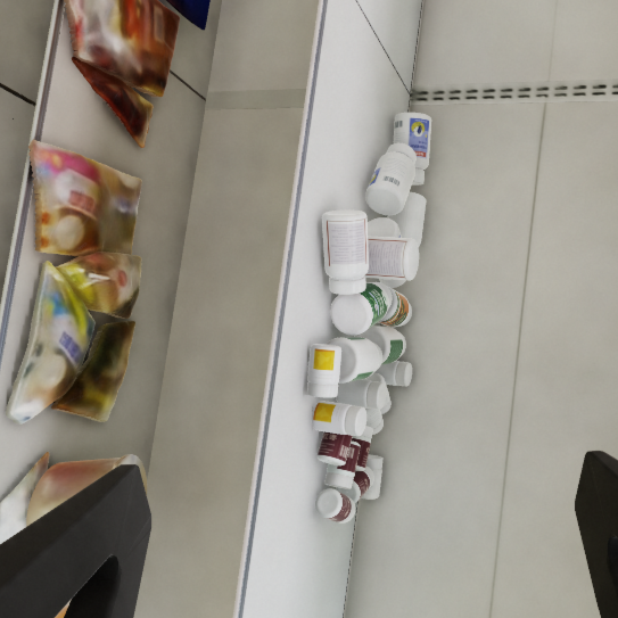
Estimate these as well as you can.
**Question:** nearer the camera? the surface at (404, 569) or the white bottle at (340, 250)
Answer in JSON.
**Answer:** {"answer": "white bottle at (340, 250)"}

**Question:** What's the camera depth reading for the surface at (260, 462), in inches? Answer in JSON.
**Answer:** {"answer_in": 23.4}

**Question:** Report the depth value at the surface at (337, 528). Report lengths in inches. Answer in JSON.
**Answer:** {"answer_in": 30.3}

**Question:** Range to the surface at (75, 590), in inches? Answer in JSON.
**Answer:** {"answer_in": 3.4}

**Question:** How far do you reckon the surface at (337, 528) is from the white bottle at (340, 250), in inches? Answer in JSON.
**Answer:** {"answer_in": 14.1}

**Question:** Give the depth of the surface at (451, 176) relative to the camera. Report lengths in inches. Answer in JSON.
**Answer:** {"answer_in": 33.2}

**Question:** What distance separates the surface at (532, 365) from the camera, in inches? Answer in JSON.
**Answer:** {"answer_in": 29.8}

